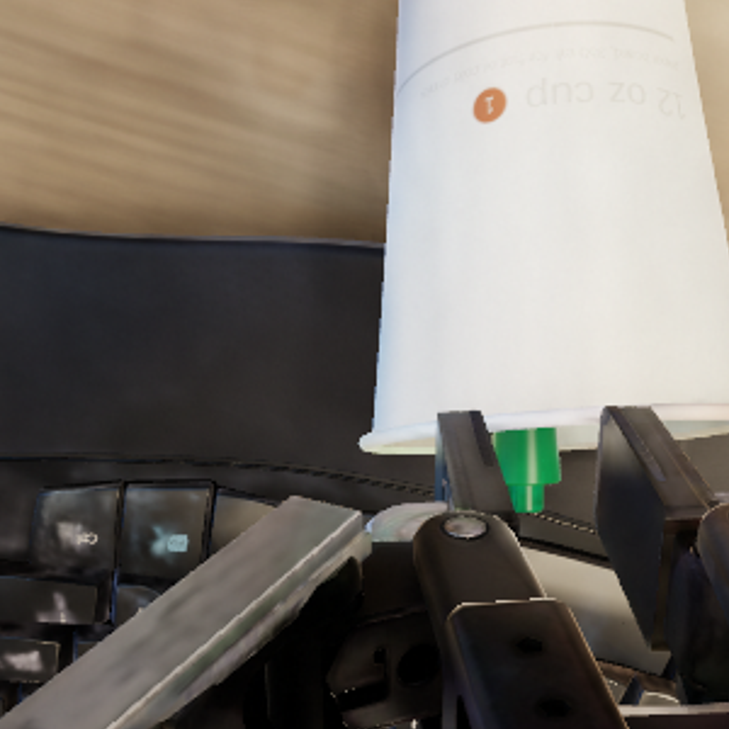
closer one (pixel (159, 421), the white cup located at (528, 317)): white cup located at (528, 317)
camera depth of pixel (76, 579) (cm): 30.9
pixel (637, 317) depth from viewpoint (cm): 21.1
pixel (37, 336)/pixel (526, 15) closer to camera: pixel (526, 15)
